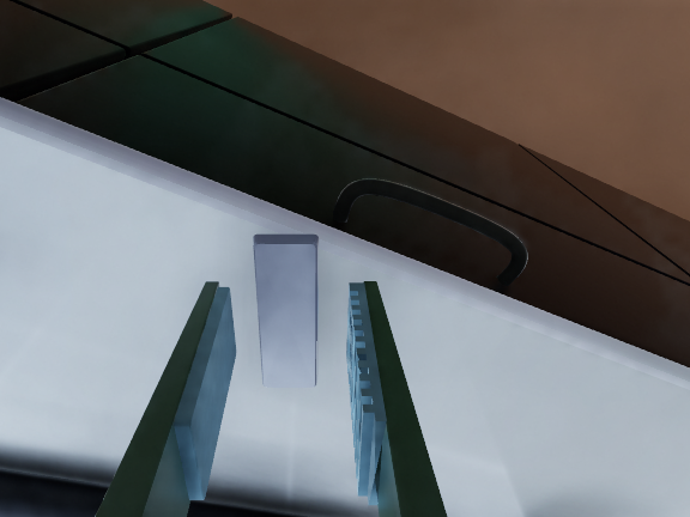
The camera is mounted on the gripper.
* **which nearer the surface at <191, 432> or the grey rectangular bar at <284, 297>:** the surface at <191, 432>
* **depth margin the surface at <30, 484> over the surface at <194, 362>:** 2.7 in
* **d(the surface at <30, 484>, the grey rectangular bar at <284, 297>):** 5.0 in
* **the surface at <280, 242> distance from lens:** 4.7 in
